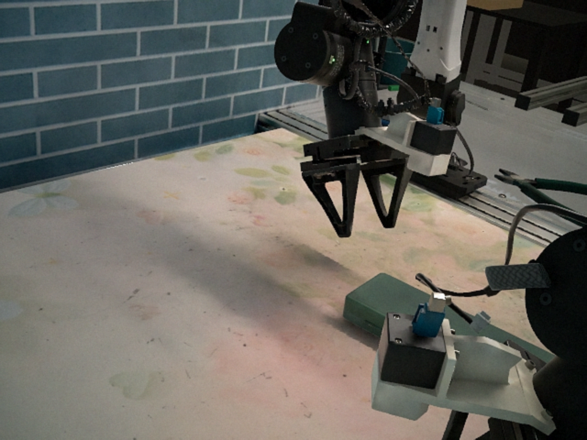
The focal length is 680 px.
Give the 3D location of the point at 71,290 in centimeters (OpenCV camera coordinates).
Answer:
(-21.7, 6.9, 66.7)

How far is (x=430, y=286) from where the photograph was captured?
0.369 meters

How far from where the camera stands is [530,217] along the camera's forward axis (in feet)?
3.101

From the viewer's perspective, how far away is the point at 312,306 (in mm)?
690

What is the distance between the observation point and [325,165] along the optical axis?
0.678 m

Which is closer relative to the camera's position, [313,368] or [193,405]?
[193,405]

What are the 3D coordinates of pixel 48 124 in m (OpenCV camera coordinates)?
(-0.330, -0.129, 0.915)

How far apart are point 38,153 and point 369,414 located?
0.602m

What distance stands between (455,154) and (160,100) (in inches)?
18.77

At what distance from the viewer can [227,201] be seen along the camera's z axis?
2.888ft

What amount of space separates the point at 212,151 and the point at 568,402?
752mm

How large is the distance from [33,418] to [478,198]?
0.686 meters

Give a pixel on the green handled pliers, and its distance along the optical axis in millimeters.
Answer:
[513,178], 1019 millimeters

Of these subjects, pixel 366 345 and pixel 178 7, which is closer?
pixel 366 345

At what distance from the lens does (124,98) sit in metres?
0.983

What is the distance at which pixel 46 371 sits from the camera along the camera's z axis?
1.840 feet

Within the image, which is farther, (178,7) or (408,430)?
(178,7)

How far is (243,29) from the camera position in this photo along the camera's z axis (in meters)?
1.089
